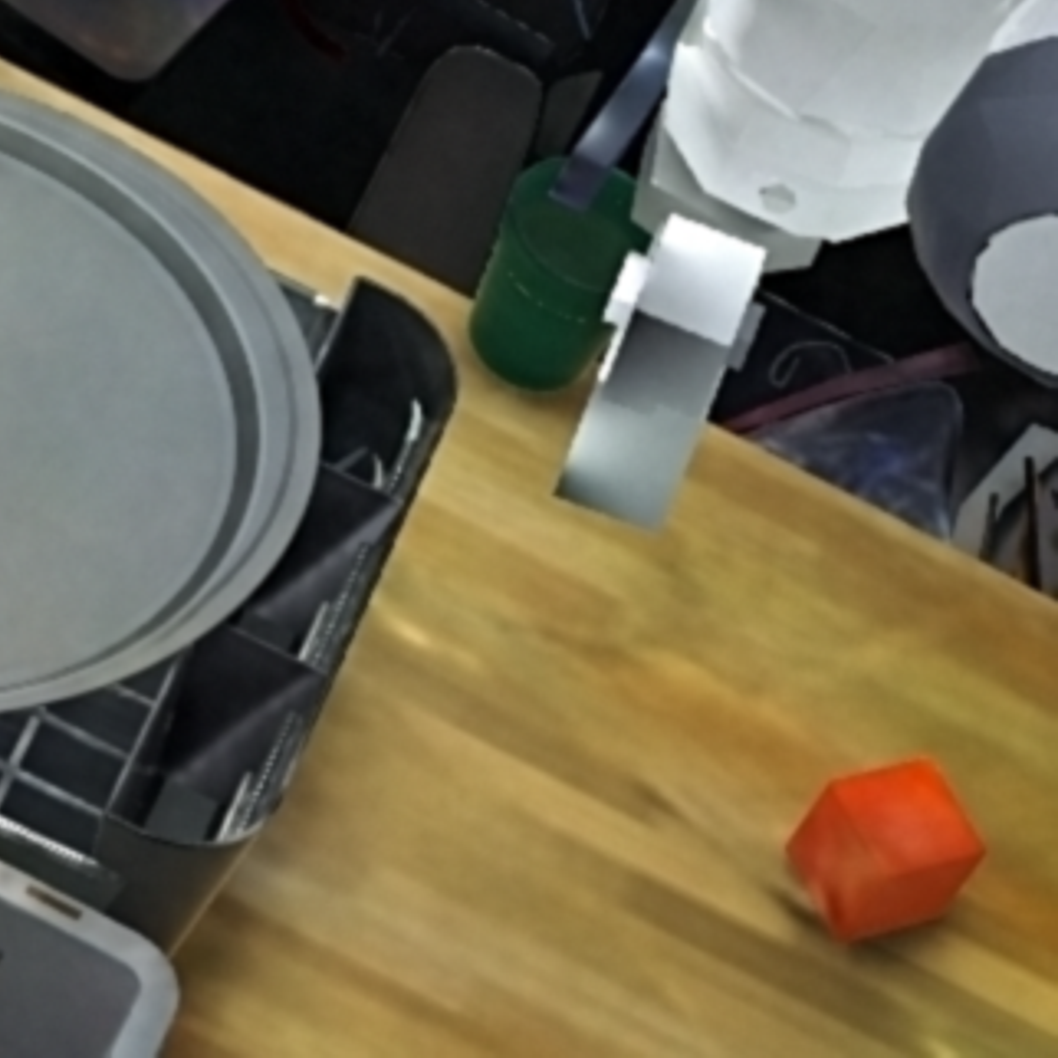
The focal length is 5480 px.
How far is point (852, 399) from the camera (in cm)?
271.2
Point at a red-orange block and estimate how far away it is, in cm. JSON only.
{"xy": [908, 865], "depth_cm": 221.0}
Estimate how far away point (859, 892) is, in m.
2.220
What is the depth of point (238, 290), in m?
2.149
